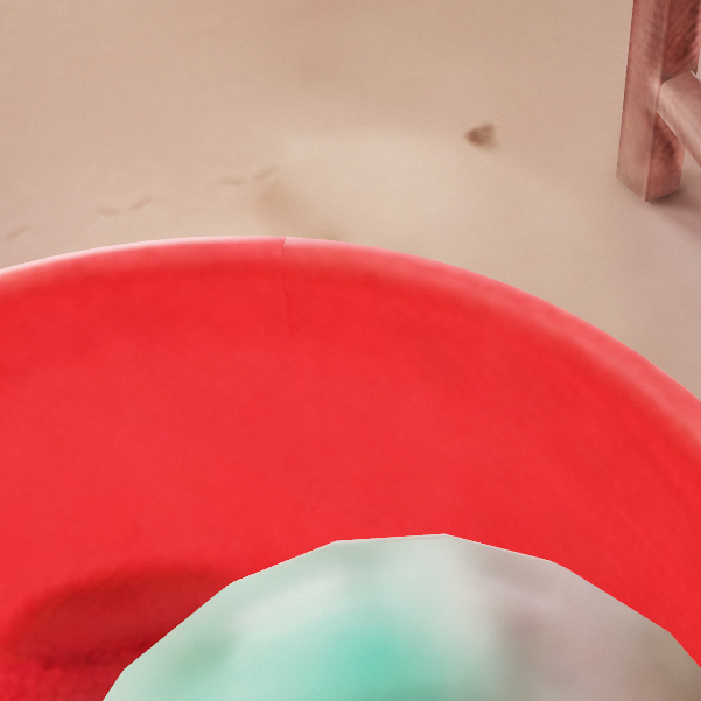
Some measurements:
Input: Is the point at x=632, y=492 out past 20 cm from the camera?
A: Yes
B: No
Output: A
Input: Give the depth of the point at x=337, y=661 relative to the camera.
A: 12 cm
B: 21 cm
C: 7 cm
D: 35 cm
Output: C
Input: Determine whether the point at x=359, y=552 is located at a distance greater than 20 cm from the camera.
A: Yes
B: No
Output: B
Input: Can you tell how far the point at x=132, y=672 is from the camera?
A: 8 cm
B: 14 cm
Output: A
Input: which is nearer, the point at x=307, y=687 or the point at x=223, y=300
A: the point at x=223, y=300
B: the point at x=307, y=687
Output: B
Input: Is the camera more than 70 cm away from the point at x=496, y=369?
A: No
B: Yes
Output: A
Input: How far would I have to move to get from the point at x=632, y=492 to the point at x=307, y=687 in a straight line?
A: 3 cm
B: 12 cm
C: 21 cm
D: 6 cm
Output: C
